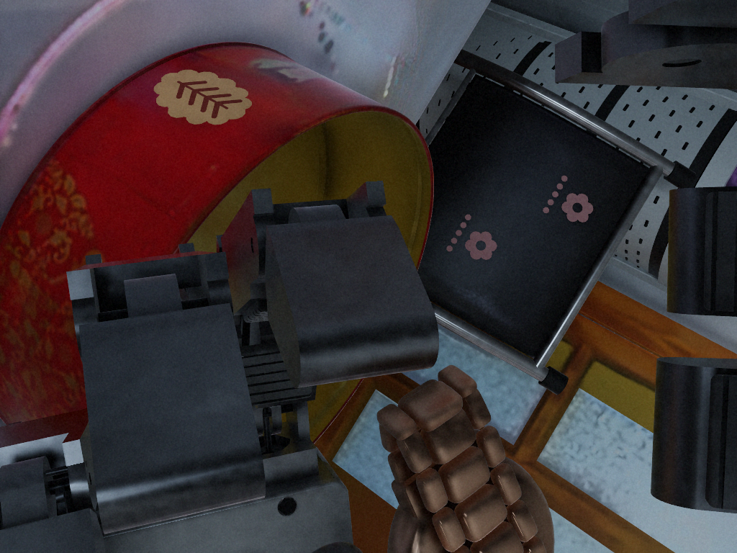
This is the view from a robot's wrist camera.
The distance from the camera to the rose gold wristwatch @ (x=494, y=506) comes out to 117 millimetres.
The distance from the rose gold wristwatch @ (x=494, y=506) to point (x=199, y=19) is 319 millimetres.
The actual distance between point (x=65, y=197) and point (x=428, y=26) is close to 329 millimetres.
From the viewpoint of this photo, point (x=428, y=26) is 558 millimetres away.
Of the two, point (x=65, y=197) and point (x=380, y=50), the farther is point (x=380, y=50).
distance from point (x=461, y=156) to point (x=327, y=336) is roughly 1034 millimetres
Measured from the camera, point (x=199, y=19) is 371 millimetres away.
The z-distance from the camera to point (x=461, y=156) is 1119 millimetres.
